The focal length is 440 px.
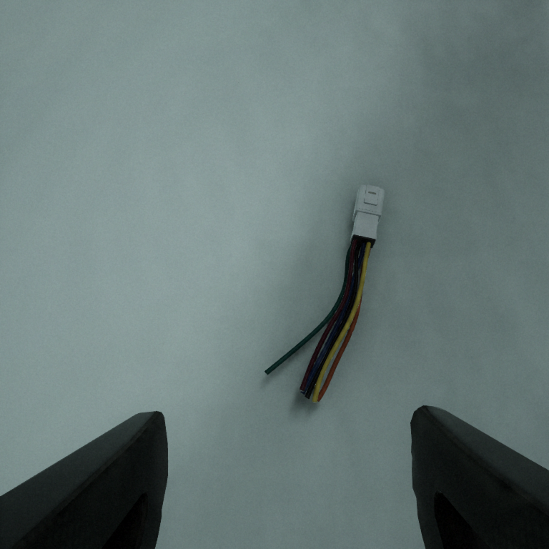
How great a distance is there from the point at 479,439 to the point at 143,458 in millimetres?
51

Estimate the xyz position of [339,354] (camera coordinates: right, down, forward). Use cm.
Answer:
(2.3, 2.8, 15.4)

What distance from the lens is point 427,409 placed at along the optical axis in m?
0.08

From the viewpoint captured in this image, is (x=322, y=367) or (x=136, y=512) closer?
(x=136, y=512)

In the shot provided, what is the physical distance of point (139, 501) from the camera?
0.234 ft

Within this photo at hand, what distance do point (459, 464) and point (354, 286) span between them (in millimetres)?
108

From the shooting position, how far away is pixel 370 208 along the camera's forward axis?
17.8 centimetres

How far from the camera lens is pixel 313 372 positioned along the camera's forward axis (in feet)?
0.48

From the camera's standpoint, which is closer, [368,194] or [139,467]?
[139,467]

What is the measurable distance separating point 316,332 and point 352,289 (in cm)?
2.3

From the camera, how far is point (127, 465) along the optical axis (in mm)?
62

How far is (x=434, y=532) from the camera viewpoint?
72mm

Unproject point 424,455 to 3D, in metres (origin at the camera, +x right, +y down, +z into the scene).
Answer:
(0.026, 0.032, 0.077)

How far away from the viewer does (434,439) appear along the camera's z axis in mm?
72

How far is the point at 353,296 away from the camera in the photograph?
0.17 m

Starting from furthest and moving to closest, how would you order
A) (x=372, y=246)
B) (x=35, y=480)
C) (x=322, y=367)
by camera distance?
(x=372, y=246) > (x=322, y=367) > (x=35, y=480)

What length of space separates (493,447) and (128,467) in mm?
52
